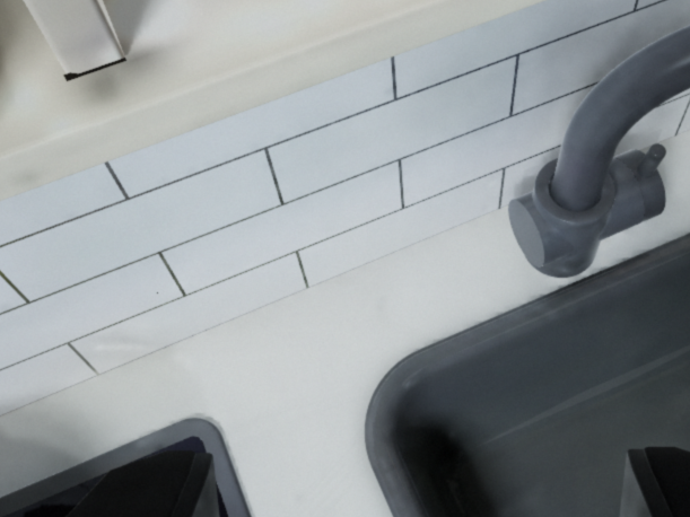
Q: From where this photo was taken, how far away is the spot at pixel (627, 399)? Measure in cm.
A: 42.3 centimetres
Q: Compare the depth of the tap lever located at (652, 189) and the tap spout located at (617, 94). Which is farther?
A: The tap lever
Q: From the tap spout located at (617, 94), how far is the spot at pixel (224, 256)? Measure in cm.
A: 16.3 centimetres
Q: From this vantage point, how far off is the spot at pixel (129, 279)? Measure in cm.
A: 34.2 centimetres
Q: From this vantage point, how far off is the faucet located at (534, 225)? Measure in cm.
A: 35.9 centimetres
